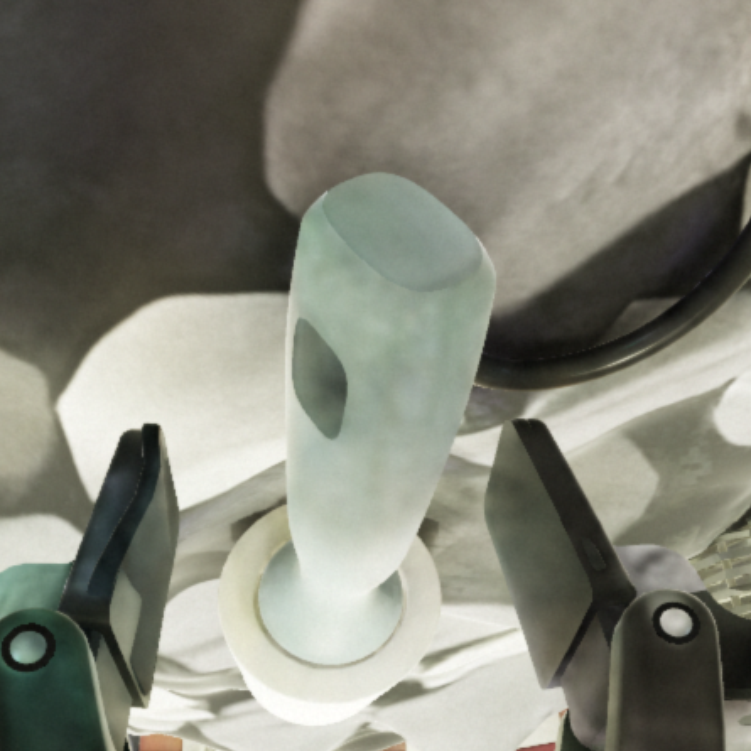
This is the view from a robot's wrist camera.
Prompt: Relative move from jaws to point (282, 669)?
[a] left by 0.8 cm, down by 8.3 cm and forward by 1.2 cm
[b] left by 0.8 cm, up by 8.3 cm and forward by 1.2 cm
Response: [a] left by 0.8 cm, down by 8.3 cm and forward by 1.2 cm

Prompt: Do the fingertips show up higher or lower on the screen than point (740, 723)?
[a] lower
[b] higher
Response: [b] higher

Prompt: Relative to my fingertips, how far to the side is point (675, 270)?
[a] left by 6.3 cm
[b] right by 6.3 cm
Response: [b] right by 6.3 cm

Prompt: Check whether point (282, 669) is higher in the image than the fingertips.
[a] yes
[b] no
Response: [b] no

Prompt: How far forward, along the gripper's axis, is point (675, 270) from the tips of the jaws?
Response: 1.2 cm

